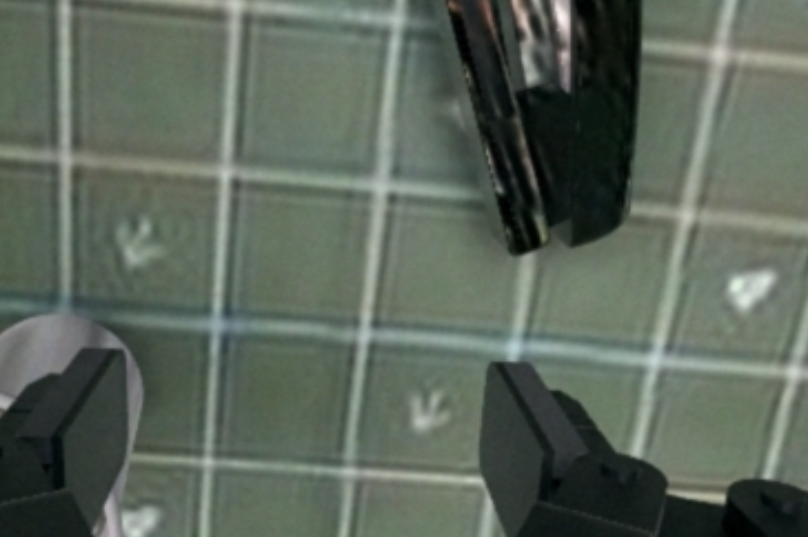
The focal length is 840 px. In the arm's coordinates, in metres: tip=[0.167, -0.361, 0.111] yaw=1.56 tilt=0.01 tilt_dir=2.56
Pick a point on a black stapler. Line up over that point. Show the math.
Black stapler: pixel (582, 32)
Spot straight below the gripper: (308, 251)
Error right in the picture ~ 0.068 m
Error up in the picture ~ 0.070 m
Picture right, in the arm's axes = (cos(yaw), sin(yaw)) = (cos(1.56), sin(1.56)) = (0.011, 1.000)
Picture up, in the arm's axes = (-sin(yaw), cos(yaw)) = (-1.000, 0.011)
Move = error right * picture right + error up * picture up = 0.068 * (0.011, 1.000) + 0.070 * (-1.000, 0.011) = (-0.069, 0.069) m
Goal = tip + move = (0.167, -0.361) + (-0.069, 0.069) = (0.098, -0.292) m
Length of the move = sqrt((-0.069)**2 + 0.069**2) = 0.098 m
Lined up before the move (within 0.02 m)? 0.098 >= 0.02, so no
